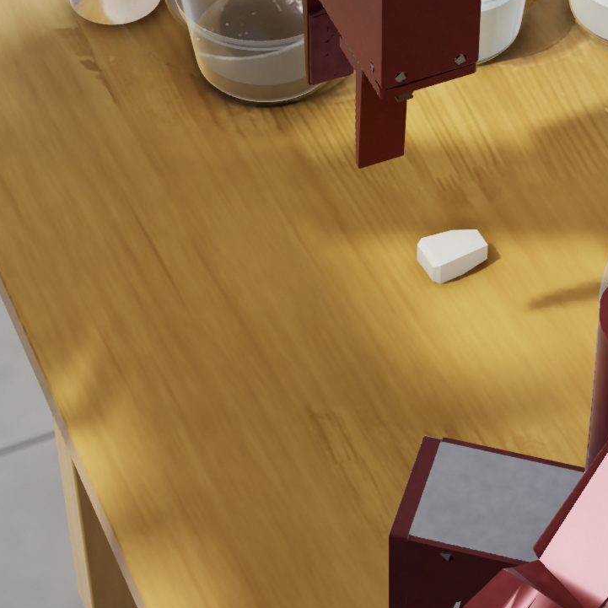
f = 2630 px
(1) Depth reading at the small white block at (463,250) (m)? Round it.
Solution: 1.3
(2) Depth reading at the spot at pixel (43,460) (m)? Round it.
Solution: 1.9
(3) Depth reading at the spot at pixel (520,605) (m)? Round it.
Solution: 0.7
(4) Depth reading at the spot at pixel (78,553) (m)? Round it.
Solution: 1.7
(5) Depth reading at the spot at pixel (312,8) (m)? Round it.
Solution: 1.2
